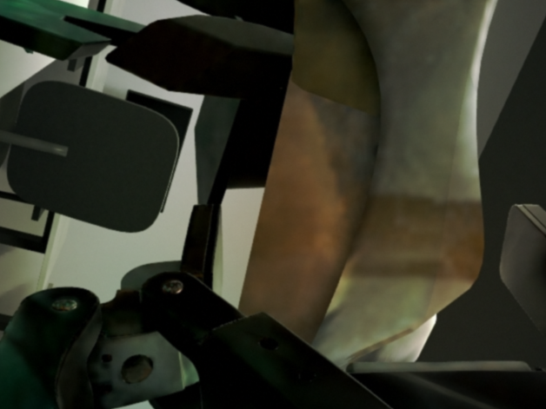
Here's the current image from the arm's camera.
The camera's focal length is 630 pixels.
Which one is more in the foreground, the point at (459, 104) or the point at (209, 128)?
point at (459, 104)
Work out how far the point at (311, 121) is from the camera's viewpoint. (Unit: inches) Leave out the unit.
5.8
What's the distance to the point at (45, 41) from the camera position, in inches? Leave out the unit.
6.1
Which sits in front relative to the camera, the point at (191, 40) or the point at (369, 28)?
point at (369, 28)
